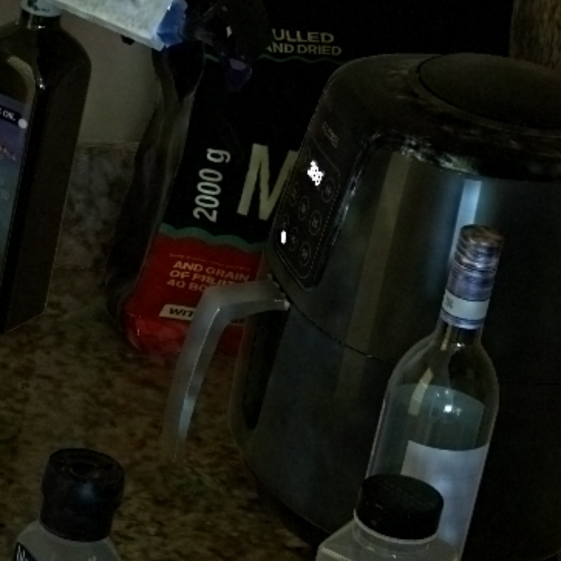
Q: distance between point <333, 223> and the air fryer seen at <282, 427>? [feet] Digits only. 0.5
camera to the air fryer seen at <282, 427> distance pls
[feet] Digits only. 9.2
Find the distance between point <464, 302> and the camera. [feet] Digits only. 8.6
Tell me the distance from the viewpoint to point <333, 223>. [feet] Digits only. 9.0
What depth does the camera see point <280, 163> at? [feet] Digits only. 10.0
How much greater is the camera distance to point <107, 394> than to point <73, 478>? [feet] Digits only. 1.6
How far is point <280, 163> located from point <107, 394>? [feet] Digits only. 0.7
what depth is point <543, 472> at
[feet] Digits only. 9.1
